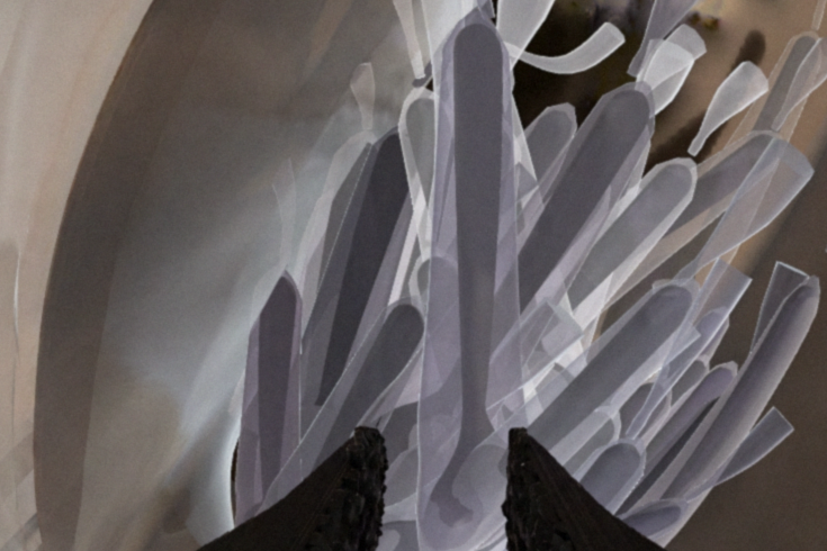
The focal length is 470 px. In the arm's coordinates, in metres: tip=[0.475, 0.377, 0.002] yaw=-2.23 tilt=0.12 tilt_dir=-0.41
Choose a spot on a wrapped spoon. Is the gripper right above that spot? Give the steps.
Wrapped spoon: at (481, 206)
Spot straight below the gripper: (448, 406)
Error right in the image ≈ 0.005 m
Error up in the image ≈ 0.047 m
Image right, in the arm's axes = (cos(yaw), sin(yaw)) = (cos(-2.23), sin(-2.23)) = (-0.612, -0.790)
Image up, in the arm's axes = (-sin(yaw), cos(yaw)) = (0.790, -0.612)
Move = error right × image right + error up × image up = 0.005 × (-0.612, -0.790) + 0.047 × (0.790, -0.612) = (0.034, -0.033) m
Target = tip + move = (0.475, 0.377) + (0.034, -0.033) = (0.509, 0.344) m
Length of the move = √(0.034² + (-0.033)²) = 0.047 m
Lined up (within 0.02 m)? 0.047 ≥ 0.02, so no
